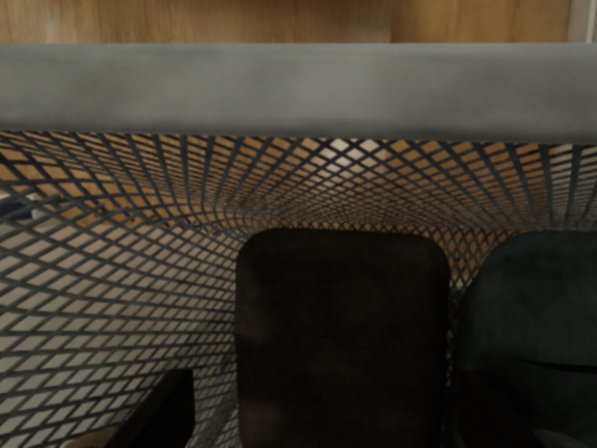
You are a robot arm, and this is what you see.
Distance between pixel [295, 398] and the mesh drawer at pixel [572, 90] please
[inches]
Somewhere around 5.5 in.
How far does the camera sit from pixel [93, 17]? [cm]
Somewhere near 104.3 cm.
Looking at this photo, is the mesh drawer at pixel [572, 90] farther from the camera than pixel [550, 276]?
no
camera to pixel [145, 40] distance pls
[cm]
Looks like 102.7 cm.
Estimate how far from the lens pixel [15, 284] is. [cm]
Estimated at 9.2 cm.
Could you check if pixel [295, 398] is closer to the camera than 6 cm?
no
